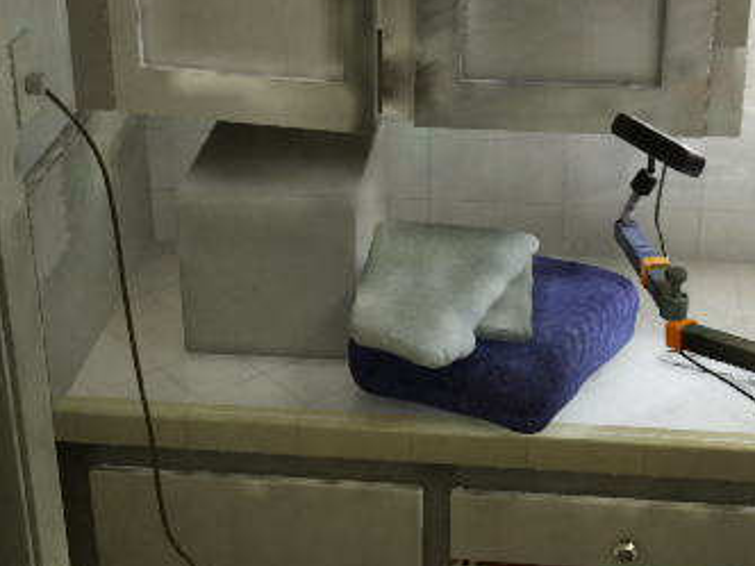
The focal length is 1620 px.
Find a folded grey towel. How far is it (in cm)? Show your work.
Pixel: (455, 283)
Edge pixels: (357, 288), (532, 303)
Size in the image = sqrt((532 - 357)^2 + (303 - 288)^2) = 176 px
True size ≈ 24.3 cm
Distance = focal length * true size / size in the image = 1620 * 24.3 / 176 = 223.7 cm
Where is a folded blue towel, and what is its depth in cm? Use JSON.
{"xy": [494, 376], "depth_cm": 214.4}
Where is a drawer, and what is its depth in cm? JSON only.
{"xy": [719, 542], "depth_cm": 217.3}
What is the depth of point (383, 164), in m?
2.560
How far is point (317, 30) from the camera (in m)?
2.181
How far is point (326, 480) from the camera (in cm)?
223.5
